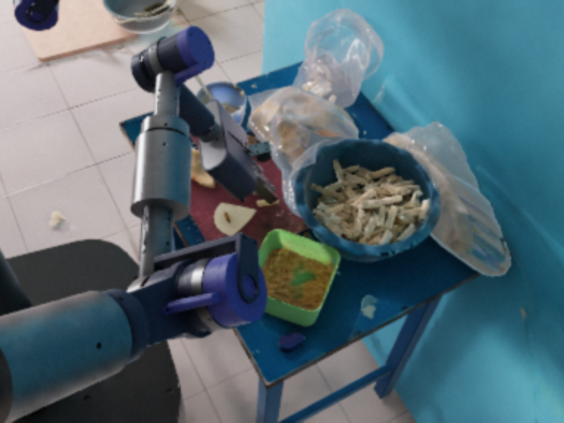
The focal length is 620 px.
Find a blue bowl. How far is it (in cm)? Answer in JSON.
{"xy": [357, 150], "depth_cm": 108.2}
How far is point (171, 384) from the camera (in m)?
1.252
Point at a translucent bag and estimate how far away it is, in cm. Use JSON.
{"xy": [458, 187], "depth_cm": 100.7}
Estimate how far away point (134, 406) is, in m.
1.221
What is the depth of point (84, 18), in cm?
257.2
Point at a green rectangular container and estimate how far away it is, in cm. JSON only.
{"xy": [291, 243], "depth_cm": 100.4}
